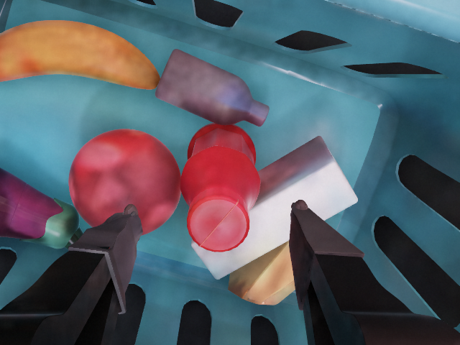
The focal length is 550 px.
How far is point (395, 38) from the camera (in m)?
0.123
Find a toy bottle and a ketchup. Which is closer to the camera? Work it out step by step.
Toy bottle: at (194, 76), depth ≈ 21.3 cm
Ketchup: at (220, 198), depth ≈ 17.1 cm
Depths: 17.1 < 21.3
Closer: ketchup
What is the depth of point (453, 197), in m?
0.255
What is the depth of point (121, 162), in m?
0.204
